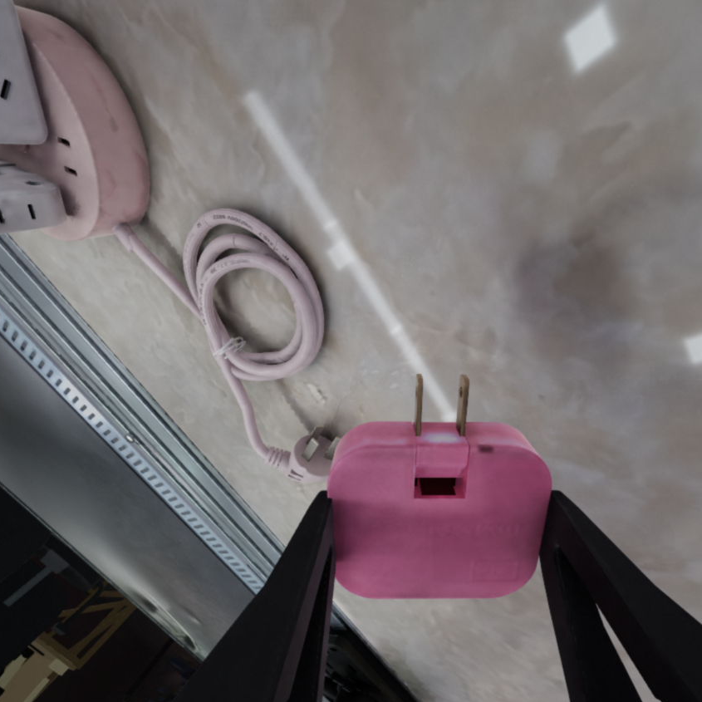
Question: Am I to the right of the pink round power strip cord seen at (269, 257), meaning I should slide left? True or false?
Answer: true

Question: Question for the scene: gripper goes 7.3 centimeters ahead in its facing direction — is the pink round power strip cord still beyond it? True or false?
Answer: true

